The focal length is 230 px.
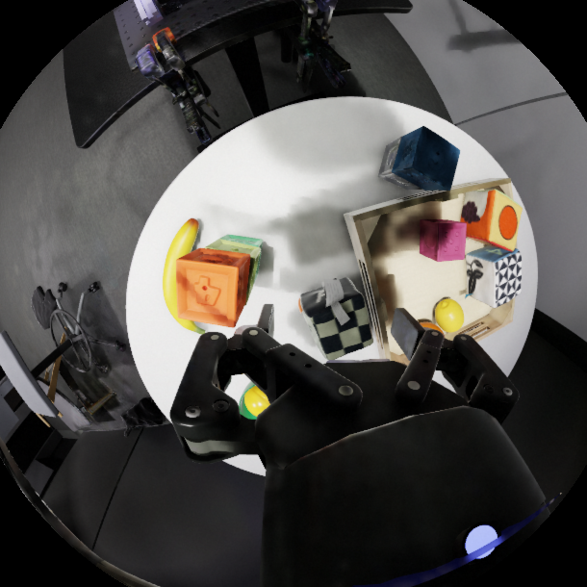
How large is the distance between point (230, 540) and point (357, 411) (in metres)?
1.15

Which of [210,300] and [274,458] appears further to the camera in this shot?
[210,300]

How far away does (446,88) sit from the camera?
65.1cm

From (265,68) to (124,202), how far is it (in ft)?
3.23

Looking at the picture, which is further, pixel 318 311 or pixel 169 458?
pixel 169 458

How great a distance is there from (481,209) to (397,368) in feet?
1.04

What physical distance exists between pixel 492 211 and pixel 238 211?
1.193 ft

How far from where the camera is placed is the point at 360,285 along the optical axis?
34.8 centimetres

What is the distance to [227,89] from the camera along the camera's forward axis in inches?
30.31

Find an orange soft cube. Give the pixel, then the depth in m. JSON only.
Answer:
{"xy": [220, 280], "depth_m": 0.178}

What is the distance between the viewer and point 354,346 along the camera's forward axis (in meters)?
0.29

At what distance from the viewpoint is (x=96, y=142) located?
2.621 ft

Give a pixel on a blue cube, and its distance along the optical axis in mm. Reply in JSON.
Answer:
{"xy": [423, 165], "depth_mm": 190}

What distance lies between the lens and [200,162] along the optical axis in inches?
10.90

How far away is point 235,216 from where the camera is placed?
30.8 cm

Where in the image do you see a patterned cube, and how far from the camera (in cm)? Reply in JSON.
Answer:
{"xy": [501, 278], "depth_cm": 25.7}

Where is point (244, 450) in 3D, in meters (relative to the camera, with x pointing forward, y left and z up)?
(0.065, 0.017, -0.053)

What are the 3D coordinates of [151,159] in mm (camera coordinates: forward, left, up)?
(877, 711, 670)

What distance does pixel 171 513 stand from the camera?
0.72m
